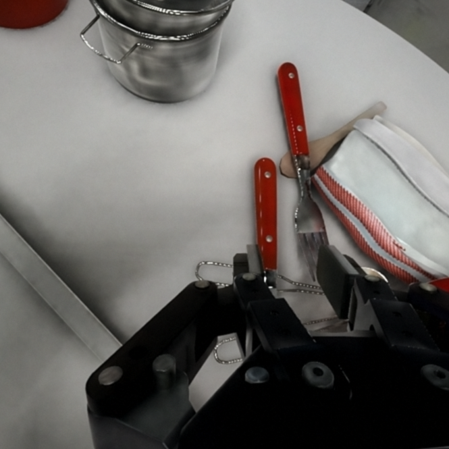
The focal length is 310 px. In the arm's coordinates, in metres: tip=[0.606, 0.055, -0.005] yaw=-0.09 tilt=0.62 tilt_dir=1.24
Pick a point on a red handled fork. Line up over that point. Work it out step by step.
Red handled fork: pixel (300, 145)
Where the gripper would land: (260, 273)
Error right in the picture ≈ 0.033 m
Error up in the picture ≈ 0.102 m
Picture right, in the arm's axes = (cos(yaw), sin(yaw)) = (cos(-0.09), sin(-0.09)) = (0.996, -0.090)
Picture up, in the arm's axes = (-sin(yaw), cos(yaw)) = (0.090, 0.996)
Move = error right * picture right + error up * picture up = 0.033 * (0.996, -0.090) + 0.102 * (0.090, 0.996) = (0.042, 0.099) m
Target = tip + move = (0.606, 0.055) + (0.042, 0.099) = (0.648, 0.154) m
Distance to move = sqrt(0.042^2 + 0.099^2) = 0.108 m
Lined up to begin with (within 0.02 m)? 0.108 >= 0.02, so no
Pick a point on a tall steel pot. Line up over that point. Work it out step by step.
Tall steel pot: pixel (163, 68)
Where the gripper would land: (260, 273)
Error right in the picture ≈ -0.075 m
Error up in the picture ≈ 0.135 m
Picture right, in the arm's axes = (cos(yaw), sin(yaw)) = (cos(-0.09), sin(-0.09)) = (0.996, -0.090)
Picture up, in the arm's axes = (-sin(yaw), cos(yaw)) = (0.090, 0.996)
Move = error right * picture right + error up * picture up = -0.075 * (0.996, -0.090) + 0.135 * (0.090, 0.996) = (-0.063, 0.141) m
Target = tip + move = (0.606, 0.055) + (-0.063, 0.141) = (0.543, 0.196) m
Distance to move = sqrt((-0.063)^2 + 0.141^2) = 0.154 m
Lined up to begin with (within 0.02 m)? 0.154 >= 0.02, so no
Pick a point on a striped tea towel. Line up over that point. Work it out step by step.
Striped tea towel: pixel (410, 221)
Where the gripper would land: (260, 273)
Error right in the picture ≈ 0.108 m
Error up in the picture ≈ 0.038 m
Picture right, in the arm's axes = (cos(yaw), sin(yaw)) = (cos(-0.09), sin(-0.09)) = (0.996, -0.090)
Picture up, in the arm's axes = (-sin(yaw), cos(yaw)) = (0.090, 0.996)
Move = error right * picture right + error up * picture up = 0.108 * (0.996, -0.090) + 0.038 * (0.090, 0.996) = (0.111, 0.028) m
Target = tip + move = (0.606, 0.055) + (0.111, 0.028) = (0.717, 0.083) m
Distance to move = sqrt(0.111^2 + 0.028^2) = 0.114 m
Lined up to begin with (within 0.02 m)? 0.114 >= 0.02, so no
